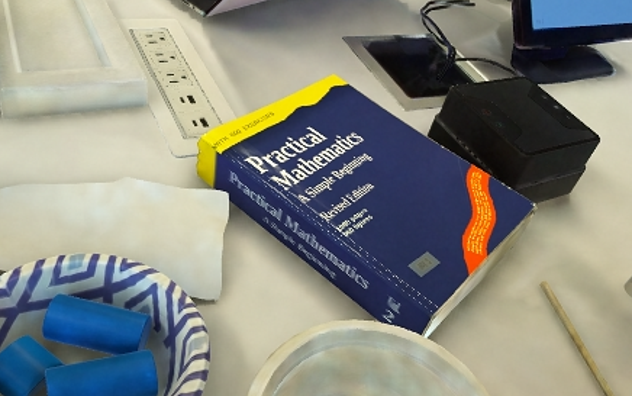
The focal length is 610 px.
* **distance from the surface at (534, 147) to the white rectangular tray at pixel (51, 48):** 470 millimeters
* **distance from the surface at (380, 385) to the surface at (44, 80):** 391 millimeters
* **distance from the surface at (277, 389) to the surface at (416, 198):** 222 millimeters
